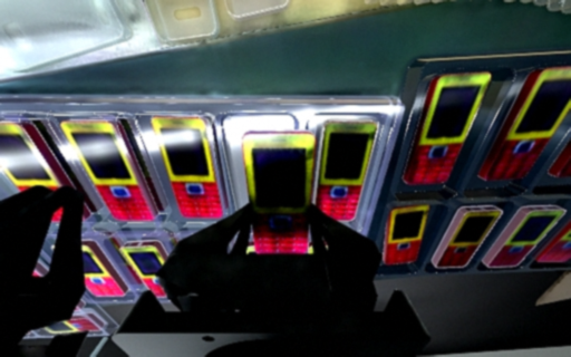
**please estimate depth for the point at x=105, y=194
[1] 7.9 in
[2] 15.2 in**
1

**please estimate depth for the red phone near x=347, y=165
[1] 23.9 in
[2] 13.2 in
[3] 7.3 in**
3

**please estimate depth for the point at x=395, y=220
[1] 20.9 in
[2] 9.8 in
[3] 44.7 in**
2

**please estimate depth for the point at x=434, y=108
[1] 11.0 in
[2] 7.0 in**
2

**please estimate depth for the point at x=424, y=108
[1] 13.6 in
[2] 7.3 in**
2

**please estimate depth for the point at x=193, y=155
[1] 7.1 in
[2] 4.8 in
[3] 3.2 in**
1

